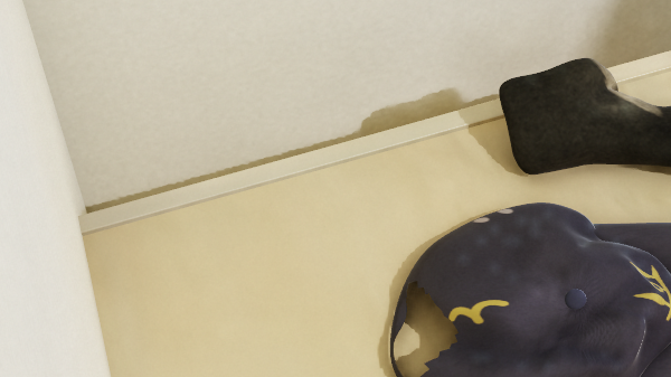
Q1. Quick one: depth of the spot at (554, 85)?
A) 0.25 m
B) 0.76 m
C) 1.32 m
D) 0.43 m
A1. C

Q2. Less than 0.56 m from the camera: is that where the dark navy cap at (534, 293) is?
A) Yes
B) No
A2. B

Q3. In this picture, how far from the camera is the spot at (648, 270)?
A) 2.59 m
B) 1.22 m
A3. B

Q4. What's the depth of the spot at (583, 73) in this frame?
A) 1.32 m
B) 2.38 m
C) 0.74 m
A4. A

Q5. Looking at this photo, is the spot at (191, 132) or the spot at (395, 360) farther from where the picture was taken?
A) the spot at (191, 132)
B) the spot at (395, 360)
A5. A

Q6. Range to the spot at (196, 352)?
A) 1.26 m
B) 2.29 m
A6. A

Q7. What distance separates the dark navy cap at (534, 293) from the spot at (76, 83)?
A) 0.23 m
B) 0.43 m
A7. B

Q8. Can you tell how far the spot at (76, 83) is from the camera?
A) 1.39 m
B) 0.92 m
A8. A

